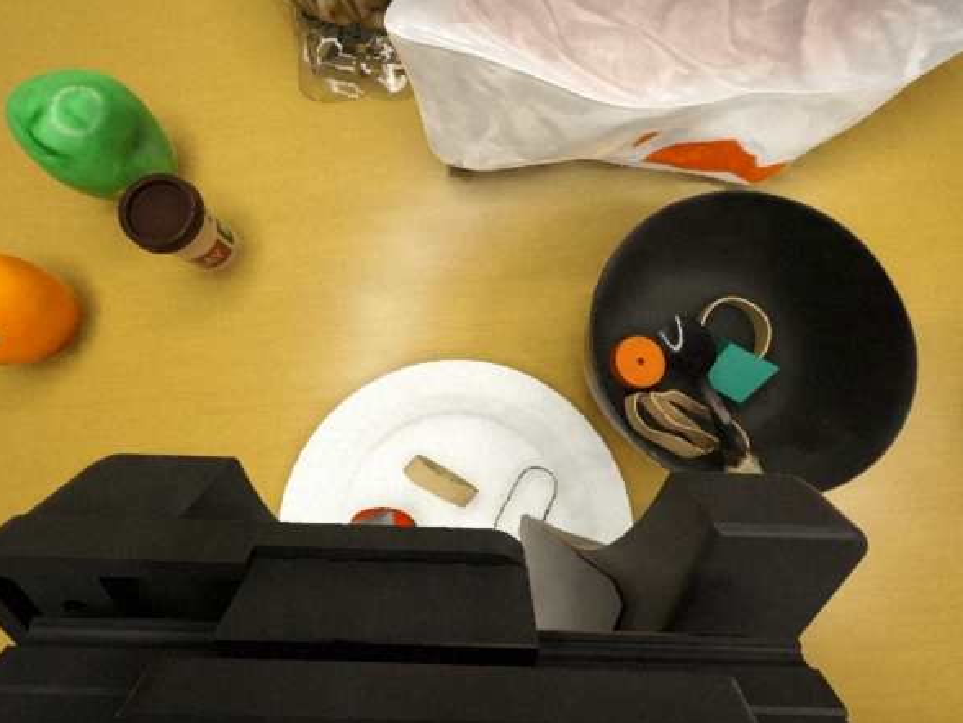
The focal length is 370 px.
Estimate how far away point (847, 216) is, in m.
0.277
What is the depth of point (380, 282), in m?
0.280
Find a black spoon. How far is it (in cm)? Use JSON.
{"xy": [677, 339], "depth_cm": 25.9}
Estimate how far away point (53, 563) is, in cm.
3.8
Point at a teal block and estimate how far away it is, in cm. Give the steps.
Position in the image: (734, 372)
Opposite edges: (727, 396), (749, 353)
Apparent size = √((749 - 727)² + (396 - 353)²) = 48 px
Actual size ≈ 3.0 cm
Distance = focal length · actual size / apparent size = 370 · 3.0 / 48 = 23.1 cm
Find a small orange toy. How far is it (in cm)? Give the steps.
Position in the image: (644, 372)
Opposite edges: (613, 375), (660, 351)
Apparent size = √((660 - 613)² + (375 - 351)²) = 53 px
Actual size ≈ 3.6 cm
Distance = focal length · actual size / apparent size = 370 · 3.6 / 53 = 25.1 cm
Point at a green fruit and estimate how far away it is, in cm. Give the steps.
Position in the image: (95, 154)
Opposite edges: (50, 176), (133, 93)
Apparent size = √((133 - 50)² + (176 - 93)²) = 117 px
Actual size ≈ 7.7 cm
Distance = focal length · actual size / apparent size = 370 · 7.7 / 117 = 24.4 cm
